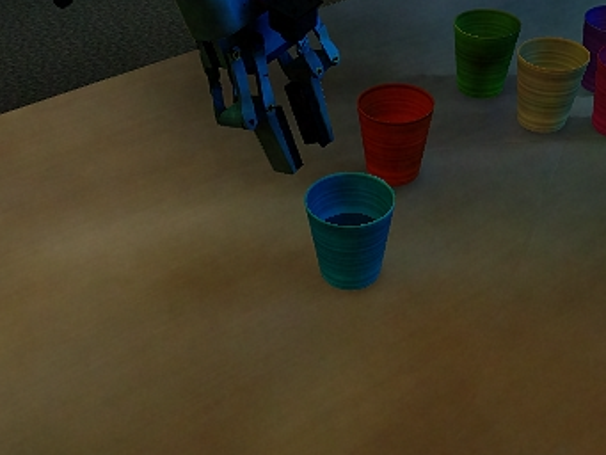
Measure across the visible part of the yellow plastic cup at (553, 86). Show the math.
Real size ≈ 10.4 cm
Edges: (553, 37), (553, 131)
Size in pixels = 131 - 37 = 94 px
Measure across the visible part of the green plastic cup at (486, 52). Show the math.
Real size ≈ 10.5 cm
Edges: (486, 8), (486, 97)
Size in pixels = 97 - 8 = 89 px
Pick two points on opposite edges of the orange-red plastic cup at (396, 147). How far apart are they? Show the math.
Real size ≈ 10.5 cm
Edges: (396, 83), (396, 186)
Size in pixels = 186 - 83 = 103 px
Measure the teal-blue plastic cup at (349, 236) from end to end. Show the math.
Real size ≈ 10.3 cm
Edges: (349, 172), (349, 289)
Size in pixels = 289 - 172 = 117 px
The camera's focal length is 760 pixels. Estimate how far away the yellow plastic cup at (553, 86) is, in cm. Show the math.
Depth = focal length · real size / size in pixels = 760 · 10.4 / 94 = 84.1 cm
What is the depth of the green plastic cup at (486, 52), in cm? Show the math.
Depth = focal length · real size / size in pixels = 760 · 10.5 / 89 = 89.7 cm
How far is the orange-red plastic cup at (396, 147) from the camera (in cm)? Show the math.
Depth = focal length · real size / size in pixels = 760 · 10.5 / 103 = 77.5 cm
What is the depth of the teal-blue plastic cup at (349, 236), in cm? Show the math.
Depth = focal length · real size / size in pixels = 760 · 10.3 / 117 = 66.9 cm
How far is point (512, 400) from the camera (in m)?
0.593
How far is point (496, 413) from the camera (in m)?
0.585
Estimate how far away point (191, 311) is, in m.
0.670
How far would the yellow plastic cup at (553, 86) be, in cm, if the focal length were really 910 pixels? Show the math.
Depth = focal length · real size / size in pixels = 910 · 10.4 / 94 = 100.7 cm
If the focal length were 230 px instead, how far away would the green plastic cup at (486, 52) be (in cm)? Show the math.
Depth = focal length · real size / size in pixels = 230 · 10.5 / 89 = 27.1 cm
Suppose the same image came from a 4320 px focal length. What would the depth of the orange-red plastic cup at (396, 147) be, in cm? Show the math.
Depth = focal length · real size / size in pixels = 4320 · 10.5 / 103 = 440.4 cm
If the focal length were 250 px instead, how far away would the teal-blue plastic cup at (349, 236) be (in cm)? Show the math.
Depth = focal length · real size / size in pixels = 250 · 10.3 / 117 = 22.0 cm
